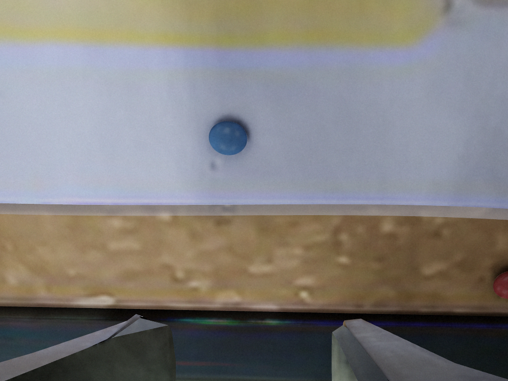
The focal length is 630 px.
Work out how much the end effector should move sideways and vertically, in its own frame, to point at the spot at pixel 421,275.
It's 4.4cm right and 6.4cm down in the gripper's frame.
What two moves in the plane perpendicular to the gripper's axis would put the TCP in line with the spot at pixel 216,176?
The alignment correction needed for the spot at pixel 216,176 in the tool frame is 1.4cm left and 3.0cm down.
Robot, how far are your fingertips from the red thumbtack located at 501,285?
Around 11.5cm to the red thumbtack located at 501,285.
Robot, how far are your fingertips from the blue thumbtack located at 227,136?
Around 7.5cm to the blue thumbtack located at 227,136.
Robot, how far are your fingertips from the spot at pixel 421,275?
Around 10.7cm to the spot at pixel 421,275.
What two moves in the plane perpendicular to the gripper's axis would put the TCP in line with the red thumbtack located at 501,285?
Shift 6.6cm right and 6.4cm down.
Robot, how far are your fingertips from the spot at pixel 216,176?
Around 8.2cm to the spot at pixel 216,176.
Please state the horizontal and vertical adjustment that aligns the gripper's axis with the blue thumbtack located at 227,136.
Go 1.0cm left and 1.6cm down.
